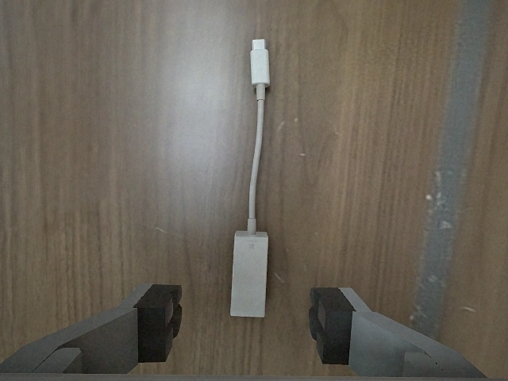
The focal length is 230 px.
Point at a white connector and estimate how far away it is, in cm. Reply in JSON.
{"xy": [255, 290], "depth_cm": 13.8}
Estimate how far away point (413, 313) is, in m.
0.16
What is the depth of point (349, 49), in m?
0.14
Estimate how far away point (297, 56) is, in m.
0.14
